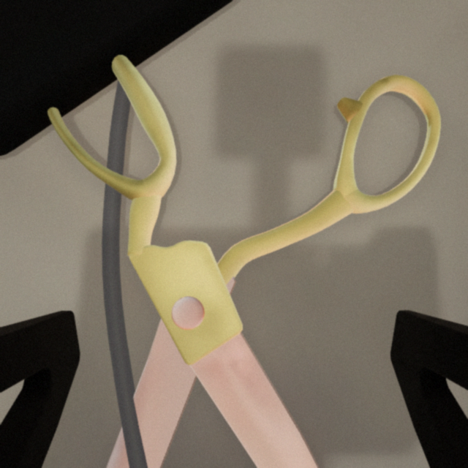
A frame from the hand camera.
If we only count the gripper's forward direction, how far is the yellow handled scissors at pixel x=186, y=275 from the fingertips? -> 36mm
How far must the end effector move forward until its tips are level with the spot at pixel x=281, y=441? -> 11mm
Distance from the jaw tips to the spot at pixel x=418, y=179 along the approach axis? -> 55mm
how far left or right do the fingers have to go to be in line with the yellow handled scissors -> left by 16mm
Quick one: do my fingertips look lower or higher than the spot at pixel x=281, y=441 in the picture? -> higher
